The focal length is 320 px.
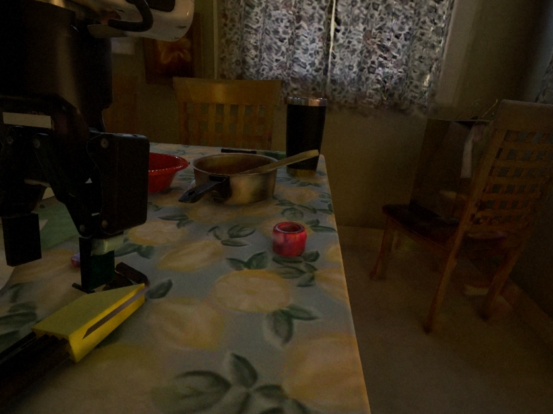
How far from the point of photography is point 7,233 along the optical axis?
232 millimetres

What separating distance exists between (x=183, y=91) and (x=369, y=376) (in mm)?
1230

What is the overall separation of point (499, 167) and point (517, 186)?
12.9 cm

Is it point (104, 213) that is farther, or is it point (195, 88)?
point (195, 88)

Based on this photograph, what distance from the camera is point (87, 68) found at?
7.56 inches

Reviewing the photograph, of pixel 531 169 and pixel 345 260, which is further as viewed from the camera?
pixel 345 260

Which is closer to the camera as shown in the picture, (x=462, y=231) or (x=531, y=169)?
(x=462, y=231)

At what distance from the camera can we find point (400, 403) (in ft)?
3.362

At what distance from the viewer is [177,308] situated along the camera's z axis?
29.7cm

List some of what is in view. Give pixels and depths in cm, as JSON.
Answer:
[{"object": "pot", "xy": [224, 182], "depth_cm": 51.6}, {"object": "chair", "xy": [503, 238], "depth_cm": 127.4}, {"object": "small red hollow cylinder", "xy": [289, 242], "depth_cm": 38.6}]

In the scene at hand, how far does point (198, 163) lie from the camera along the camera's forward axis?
0.609 metres

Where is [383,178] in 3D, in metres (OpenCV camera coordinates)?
(0.625, -0.163, 1.859)

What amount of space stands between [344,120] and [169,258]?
1.564 m

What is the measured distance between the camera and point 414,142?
1.770 meters

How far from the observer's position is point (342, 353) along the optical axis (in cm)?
25.7

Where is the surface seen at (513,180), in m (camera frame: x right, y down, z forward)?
(0.844, -0.095, 1.133)

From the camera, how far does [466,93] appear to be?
1.658 meters

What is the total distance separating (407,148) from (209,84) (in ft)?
3.779
